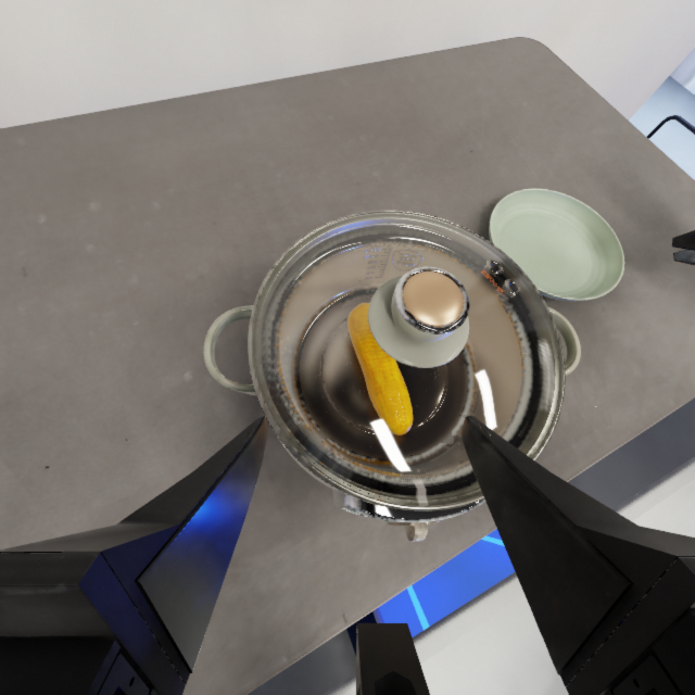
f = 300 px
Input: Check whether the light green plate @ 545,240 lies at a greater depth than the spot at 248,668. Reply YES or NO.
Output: YES
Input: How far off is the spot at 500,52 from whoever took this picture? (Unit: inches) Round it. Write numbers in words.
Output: Twenty-five inches
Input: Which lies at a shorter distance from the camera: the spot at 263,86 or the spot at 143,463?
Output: The spot at 143,463
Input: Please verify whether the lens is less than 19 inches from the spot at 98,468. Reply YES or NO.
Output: YES
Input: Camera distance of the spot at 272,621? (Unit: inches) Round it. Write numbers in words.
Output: Ten inches
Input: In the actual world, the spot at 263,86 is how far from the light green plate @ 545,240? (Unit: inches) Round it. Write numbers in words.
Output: Twenty-two inches
